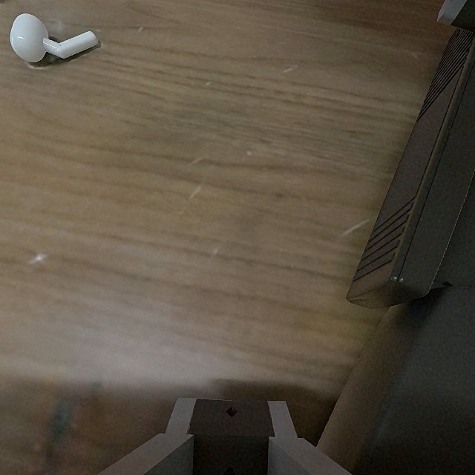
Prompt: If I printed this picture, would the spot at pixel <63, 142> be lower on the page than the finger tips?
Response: No.

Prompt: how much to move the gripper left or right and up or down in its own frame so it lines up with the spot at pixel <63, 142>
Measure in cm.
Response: 7.6 cm to the left and 9.4 cm up.

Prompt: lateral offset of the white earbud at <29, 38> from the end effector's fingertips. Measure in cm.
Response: 9.4 cm to the left.

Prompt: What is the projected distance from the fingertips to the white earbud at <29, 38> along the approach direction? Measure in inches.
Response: Roughly 2.1 in.

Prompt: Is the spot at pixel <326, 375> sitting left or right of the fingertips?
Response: Right.

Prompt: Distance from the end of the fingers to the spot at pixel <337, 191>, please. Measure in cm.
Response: Roughly 9.5 cm.

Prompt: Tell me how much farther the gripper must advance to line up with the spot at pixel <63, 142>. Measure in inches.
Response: Roughly 2.0 in.

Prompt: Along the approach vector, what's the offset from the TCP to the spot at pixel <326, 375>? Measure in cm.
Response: Roughly 2.0 cm.

